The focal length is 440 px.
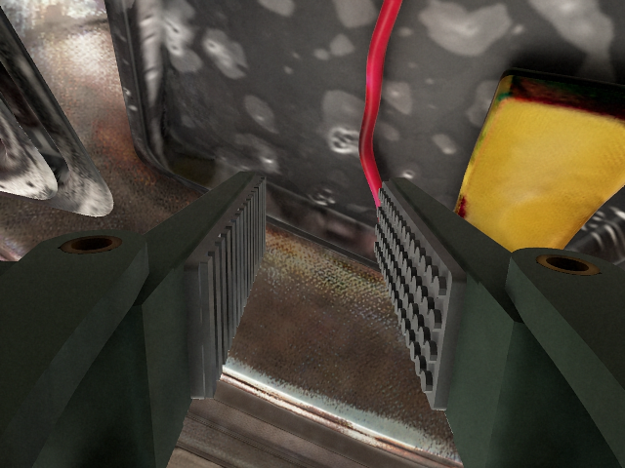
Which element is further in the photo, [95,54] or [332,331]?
[332,331]

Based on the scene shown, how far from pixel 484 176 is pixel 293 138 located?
0.106 metres

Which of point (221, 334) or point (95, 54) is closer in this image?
point (221, 334)

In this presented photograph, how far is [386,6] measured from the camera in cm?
15.4

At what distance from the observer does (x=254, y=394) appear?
0.291 metres

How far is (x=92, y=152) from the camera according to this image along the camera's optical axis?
0.914ft

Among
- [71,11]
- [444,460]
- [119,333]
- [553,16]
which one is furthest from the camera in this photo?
[444,460]

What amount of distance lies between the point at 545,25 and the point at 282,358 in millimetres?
232

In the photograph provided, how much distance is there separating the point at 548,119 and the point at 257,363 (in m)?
0.218

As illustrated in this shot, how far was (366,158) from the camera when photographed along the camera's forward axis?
0.727ft

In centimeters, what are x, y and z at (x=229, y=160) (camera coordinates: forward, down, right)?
(28.3, -4.8, -5.4)

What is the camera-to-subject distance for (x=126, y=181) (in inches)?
11.53

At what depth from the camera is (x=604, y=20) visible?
0.148 m

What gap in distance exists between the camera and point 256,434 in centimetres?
34.6

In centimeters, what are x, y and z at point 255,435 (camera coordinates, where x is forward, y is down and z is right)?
(34.6, 16.0, -4.5)

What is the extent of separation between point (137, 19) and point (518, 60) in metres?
0.166

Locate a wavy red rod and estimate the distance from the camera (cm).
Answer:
(365, 133), 20.9 cm

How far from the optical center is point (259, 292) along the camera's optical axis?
305 millimetres
